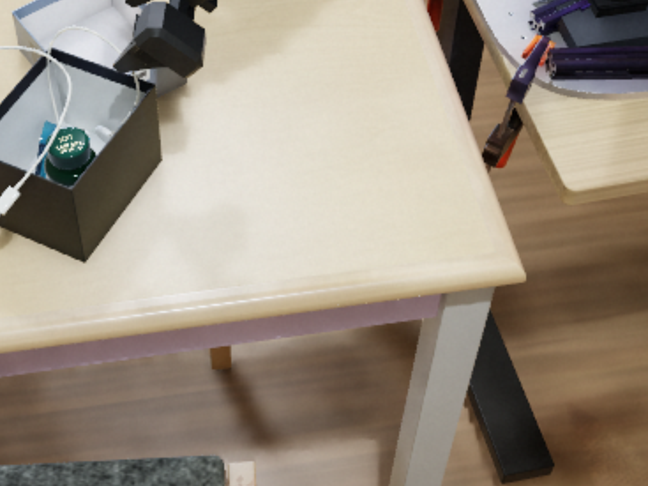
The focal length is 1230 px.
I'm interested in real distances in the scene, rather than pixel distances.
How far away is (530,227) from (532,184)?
0.333ft

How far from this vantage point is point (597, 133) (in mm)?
1365

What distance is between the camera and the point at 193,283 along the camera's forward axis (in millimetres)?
1169

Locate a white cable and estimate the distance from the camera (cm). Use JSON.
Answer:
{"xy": [0, 209], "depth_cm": 108.7}

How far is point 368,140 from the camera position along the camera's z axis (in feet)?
4.24

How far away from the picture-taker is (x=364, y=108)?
1321 mm

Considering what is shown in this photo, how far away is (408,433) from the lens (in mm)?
1498

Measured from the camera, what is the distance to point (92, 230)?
3.823 ft

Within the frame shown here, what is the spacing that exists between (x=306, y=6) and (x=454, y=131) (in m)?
0.25

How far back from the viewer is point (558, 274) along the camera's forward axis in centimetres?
216.9

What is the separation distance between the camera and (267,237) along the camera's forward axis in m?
1.21

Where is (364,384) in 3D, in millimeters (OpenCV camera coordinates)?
(65, 229, 2013)

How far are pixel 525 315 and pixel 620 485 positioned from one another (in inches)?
13.05

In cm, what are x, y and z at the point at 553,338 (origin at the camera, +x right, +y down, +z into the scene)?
(38.1, 15.9, 208.6)
